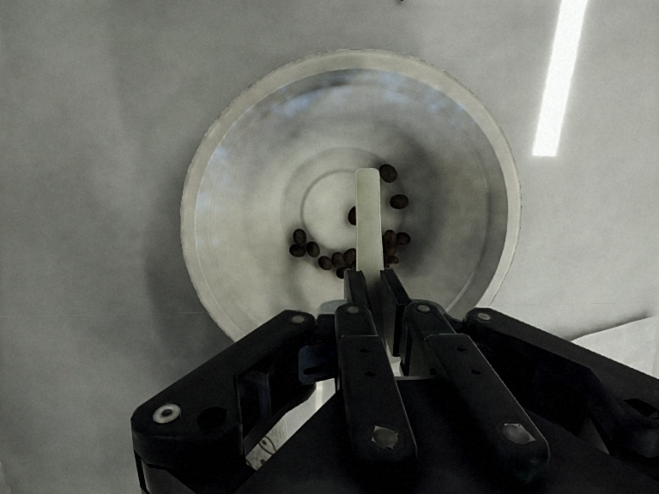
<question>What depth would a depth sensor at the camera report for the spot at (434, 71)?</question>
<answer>Close to 14.9 centimetres.</answer>
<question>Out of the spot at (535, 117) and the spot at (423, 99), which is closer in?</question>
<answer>the spot at (423, 99)</answer>
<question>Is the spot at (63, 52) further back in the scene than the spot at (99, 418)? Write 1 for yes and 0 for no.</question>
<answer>0</answer>
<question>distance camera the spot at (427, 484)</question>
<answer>Estimated at 6.7 centimetres.</answer>
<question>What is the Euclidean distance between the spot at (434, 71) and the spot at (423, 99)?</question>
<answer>Approximately 1.4 centimetres.</answer>
